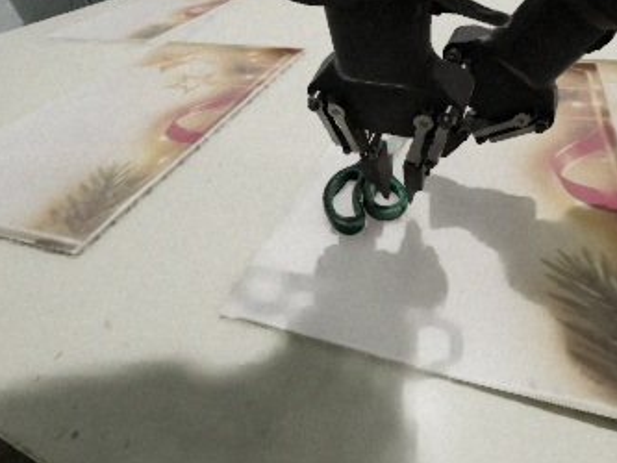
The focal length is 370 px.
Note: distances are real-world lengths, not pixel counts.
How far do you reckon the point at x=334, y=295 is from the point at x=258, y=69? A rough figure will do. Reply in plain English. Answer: As the crow flies, the point at x=334, y=295 to the point at x=258, y=69 is 45 centimetres.
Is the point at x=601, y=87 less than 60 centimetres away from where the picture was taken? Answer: Yep.
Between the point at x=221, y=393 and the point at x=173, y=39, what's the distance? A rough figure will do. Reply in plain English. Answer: A straight line from the point at x=221, y=393 to the point at x=173, y=39 would be 74 centimetres long.
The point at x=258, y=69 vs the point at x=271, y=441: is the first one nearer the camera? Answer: Nope.
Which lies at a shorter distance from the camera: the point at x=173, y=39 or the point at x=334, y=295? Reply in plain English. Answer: Of the point at x=173, y=39 and the point at x=334, y=295, the camera is closer to the point at x=334, y=295.
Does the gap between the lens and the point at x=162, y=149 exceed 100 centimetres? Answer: Nope.
